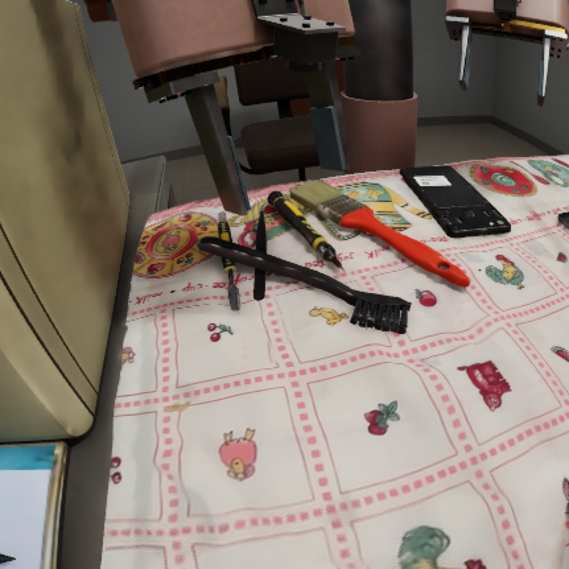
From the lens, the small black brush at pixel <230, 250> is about 30.7 centimeters away.
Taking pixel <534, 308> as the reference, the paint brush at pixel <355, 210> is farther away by 10.0 centimeters.
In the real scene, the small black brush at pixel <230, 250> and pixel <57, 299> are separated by 15.0 centimeters, point to point.
